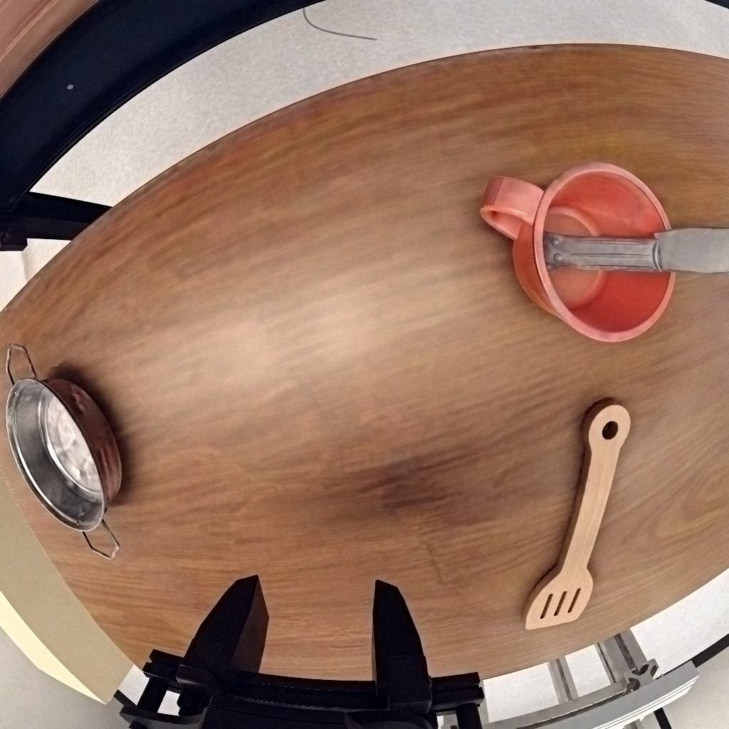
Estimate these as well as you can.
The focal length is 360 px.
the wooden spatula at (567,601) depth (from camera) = 6.4 inches
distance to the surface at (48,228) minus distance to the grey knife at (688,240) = 10.9 inches
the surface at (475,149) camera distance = 5.0 inches
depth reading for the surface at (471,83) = 4.7 inches
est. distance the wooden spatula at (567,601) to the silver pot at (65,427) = 13.2 inches
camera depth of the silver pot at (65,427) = 6.9 inches
